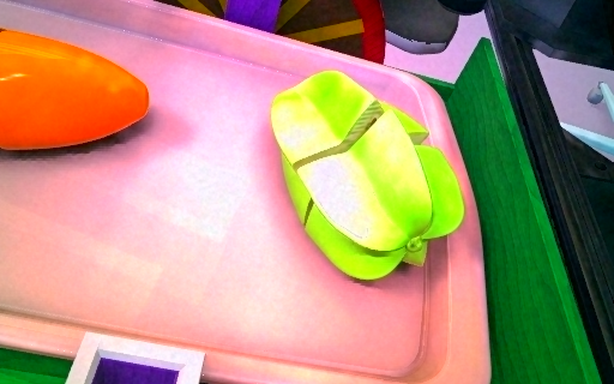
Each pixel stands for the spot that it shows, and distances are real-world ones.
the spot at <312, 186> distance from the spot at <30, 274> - 7.7 cm.
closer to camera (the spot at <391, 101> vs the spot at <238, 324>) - The spot at <238, 324>.
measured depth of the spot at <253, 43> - 21.7 cm.
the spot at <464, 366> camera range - 13.8 cm.
